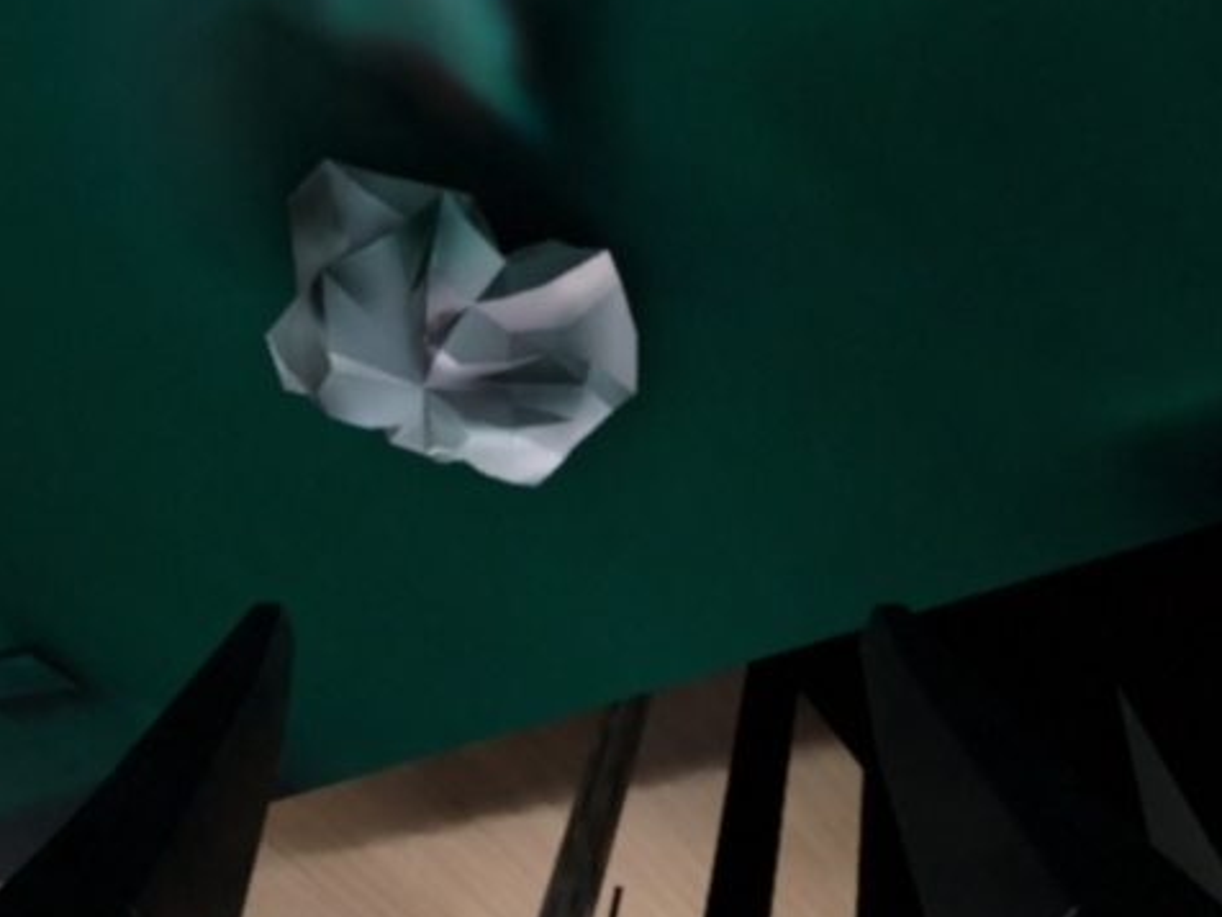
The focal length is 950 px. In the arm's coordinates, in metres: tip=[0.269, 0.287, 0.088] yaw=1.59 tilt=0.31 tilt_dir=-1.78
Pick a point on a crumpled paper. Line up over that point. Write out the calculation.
Crumpled paper: at (553, 363)
Where the gripper would land: (695, 305)
Error right in the picture ≈ -0.026 m
Error up in the picture ≈ -0.002 m
Picture right, in the arm's axes = (cos(yaw), sin(yaw)) = (cos(1.59), sin(1.59)) = (-0.019, 1.000)
Picture up, in the arm's axes = (-sin(yaw), cos(yaw)) = (-1.000, -0.019)
Move = error right * picture right + error up * picture up = -0.026 * (-0.019, 1.000) + (-0.002) * (-1.000, -0.019) = (0.002, -0.026) m
Target = tip + move = (0.269, 0.287) + (0.002, -0.026) = (0.271, 0.261) m
Distance to move = sqrt(0.002^2 + (-0.026)^2) = 0.026 m
Lined up before moving (within 0.02 m)? 0.026 >= 0.02, so no
